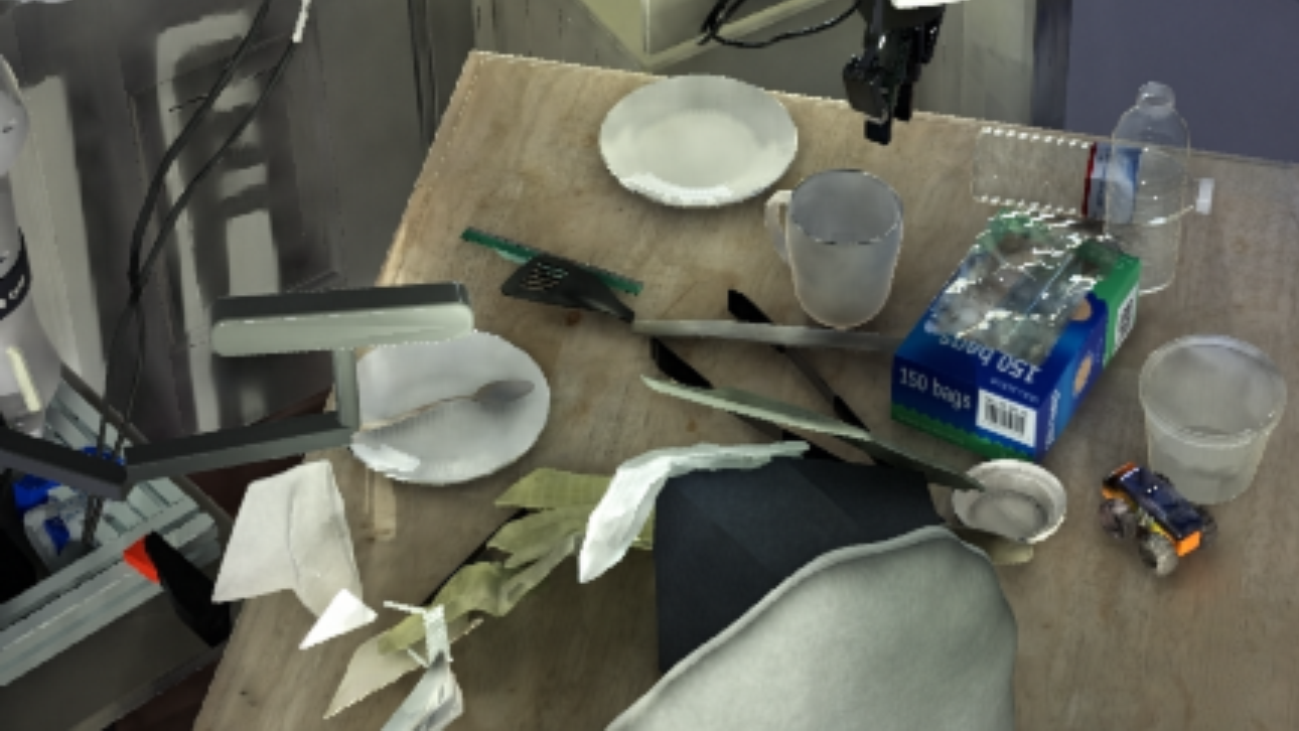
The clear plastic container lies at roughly 272 cm from the camera.
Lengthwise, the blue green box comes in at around 22 cm.
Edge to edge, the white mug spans 10 cm.
